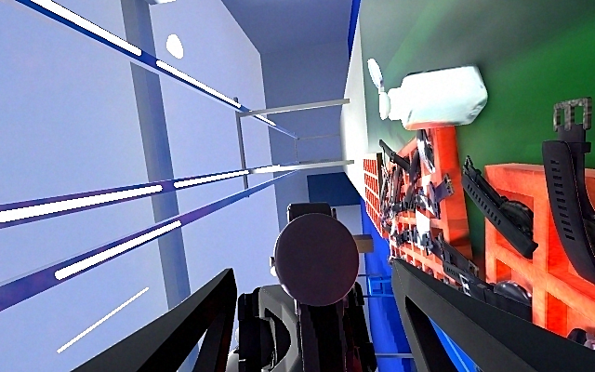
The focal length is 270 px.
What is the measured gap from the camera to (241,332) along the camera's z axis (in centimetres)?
20.7

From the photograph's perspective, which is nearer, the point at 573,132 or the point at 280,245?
the point at 280,245

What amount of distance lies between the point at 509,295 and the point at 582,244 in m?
0.117

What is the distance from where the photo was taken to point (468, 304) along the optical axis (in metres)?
0.067

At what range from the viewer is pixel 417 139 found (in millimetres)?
445

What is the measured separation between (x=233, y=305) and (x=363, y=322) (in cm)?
14.9

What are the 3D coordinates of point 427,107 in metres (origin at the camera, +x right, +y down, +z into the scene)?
(0.159, -0.096, 0.325)

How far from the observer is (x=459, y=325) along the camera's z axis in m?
0.064

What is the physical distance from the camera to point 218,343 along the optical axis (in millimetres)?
92

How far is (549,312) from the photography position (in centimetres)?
21.5

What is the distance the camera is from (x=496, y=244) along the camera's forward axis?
10.86 inches

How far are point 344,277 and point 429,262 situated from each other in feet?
1.435

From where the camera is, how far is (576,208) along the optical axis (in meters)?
0.165

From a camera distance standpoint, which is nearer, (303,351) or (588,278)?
(303,351)

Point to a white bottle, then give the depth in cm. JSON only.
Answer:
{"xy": [427, 96], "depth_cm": 32.5}

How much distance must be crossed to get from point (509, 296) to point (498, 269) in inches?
1.16

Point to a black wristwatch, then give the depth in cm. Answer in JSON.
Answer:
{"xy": [572, 203], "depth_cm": 16.6}

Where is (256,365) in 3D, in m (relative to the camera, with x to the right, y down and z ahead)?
(-0.031, 0.133, 0.198)

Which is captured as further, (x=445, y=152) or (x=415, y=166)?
(x=415, y=166)
